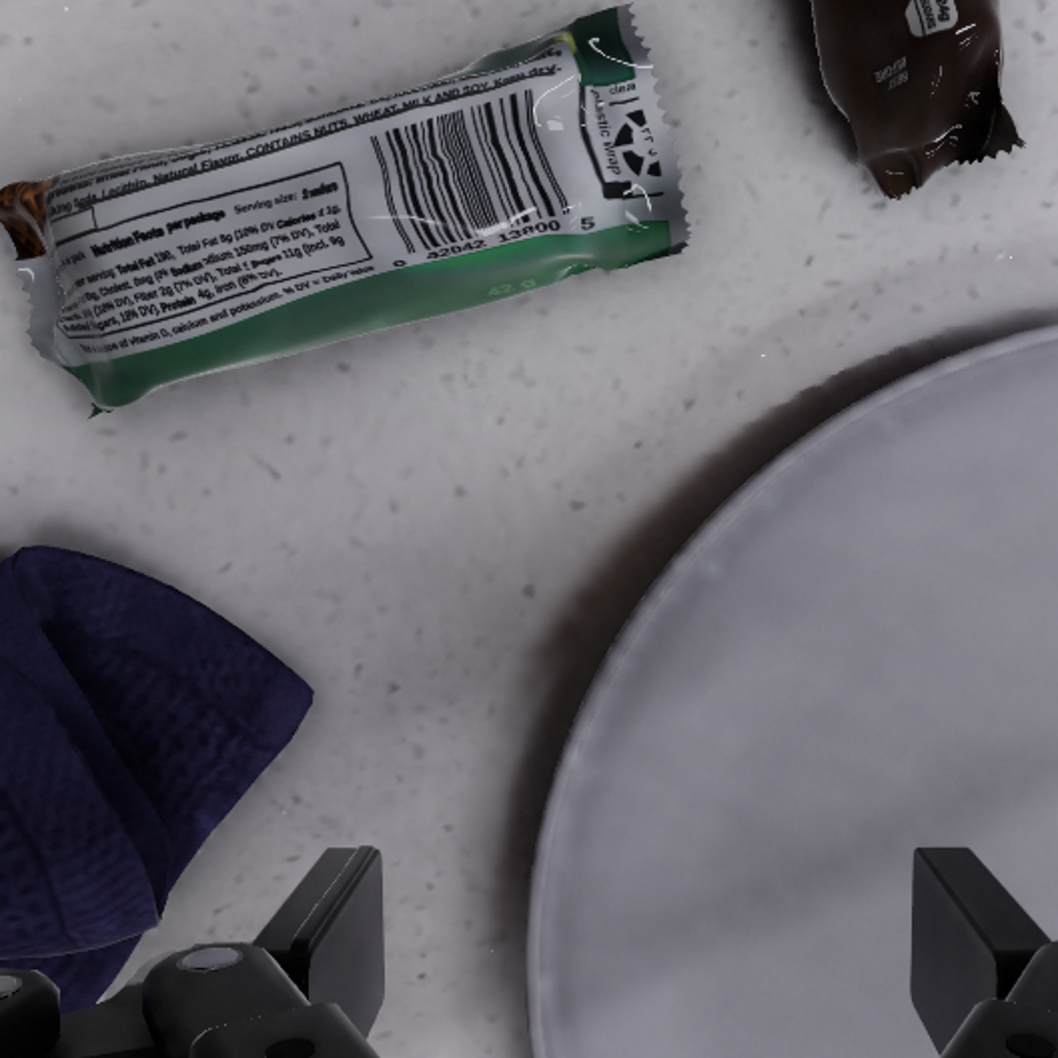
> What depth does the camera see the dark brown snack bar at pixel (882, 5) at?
22 centimeters
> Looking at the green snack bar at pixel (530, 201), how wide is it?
4 centimeters
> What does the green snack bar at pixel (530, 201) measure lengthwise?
14 centimeters
